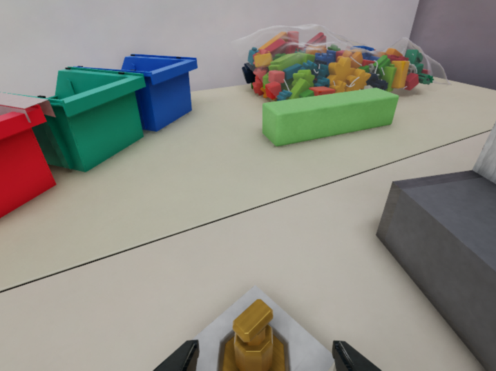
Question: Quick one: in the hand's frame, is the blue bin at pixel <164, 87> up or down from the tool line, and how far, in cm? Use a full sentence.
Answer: In gripper coordinates, the vertical correction needed to align with the blue bin at pixel <164, 87> is 7.8 cm up.

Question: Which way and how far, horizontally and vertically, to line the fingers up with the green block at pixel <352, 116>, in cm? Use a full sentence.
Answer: Aiming the tool tip at the green block at pixel <352, 116> without moving forward requires 12.2 cm to the right and 4.1 cm up.

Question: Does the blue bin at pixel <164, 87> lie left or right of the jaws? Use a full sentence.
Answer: To line up with the blue bin at pixel <164, 87>, the gripper must shift left.

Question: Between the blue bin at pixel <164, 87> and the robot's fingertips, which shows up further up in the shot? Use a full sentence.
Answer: In the shot, the blue bin at pixel <164, 87> appears further up.

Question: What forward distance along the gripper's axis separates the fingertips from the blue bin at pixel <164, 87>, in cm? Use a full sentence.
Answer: The fingertips would draw level with the blue bin at pixel <164, 87> after a forward move of 32.3 cm.

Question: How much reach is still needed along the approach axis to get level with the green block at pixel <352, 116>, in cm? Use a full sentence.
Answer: Along the gripper's pointing direction, the green block at pixel <352, 116> lies ahead of the fingertips by 29.8 cm.

